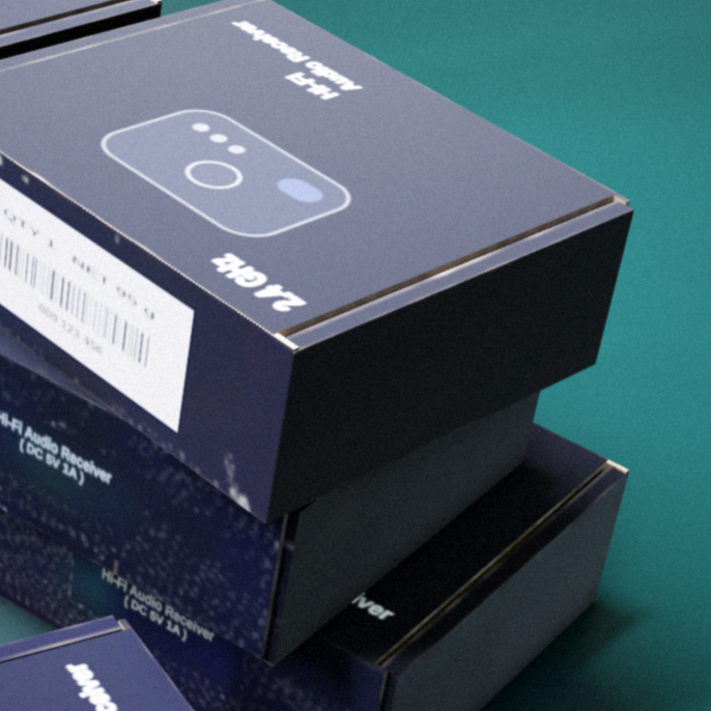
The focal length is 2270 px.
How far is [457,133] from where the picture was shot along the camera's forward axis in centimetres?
44.3

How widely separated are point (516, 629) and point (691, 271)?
0.651ft

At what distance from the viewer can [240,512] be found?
0.399 m

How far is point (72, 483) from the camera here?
42.1 cm

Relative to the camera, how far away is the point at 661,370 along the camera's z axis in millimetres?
587

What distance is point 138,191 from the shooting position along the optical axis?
0.404 meters

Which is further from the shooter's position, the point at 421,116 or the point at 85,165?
the point at 421,116

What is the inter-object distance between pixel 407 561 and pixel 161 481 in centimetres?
6.1

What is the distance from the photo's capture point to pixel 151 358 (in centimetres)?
39.5

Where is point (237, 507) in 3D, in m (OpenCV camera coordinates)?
(-0.021, 0.027, 0.399)

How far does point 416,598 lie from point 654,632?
0.269ft

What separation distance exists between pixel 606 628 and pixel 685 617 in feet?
0.065

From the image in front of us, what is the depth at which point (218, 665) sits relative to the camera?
43.9 cm

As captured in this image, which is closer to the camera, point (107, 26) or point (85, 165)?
point (85, 165)

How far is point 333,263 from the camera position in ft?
1.290

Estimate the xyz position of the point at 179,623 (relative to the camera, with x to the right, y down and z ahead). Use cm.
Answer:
(-3.4, 5.2, 44.1)

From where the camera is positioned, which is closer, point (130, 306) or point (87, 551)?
point (130, 306)
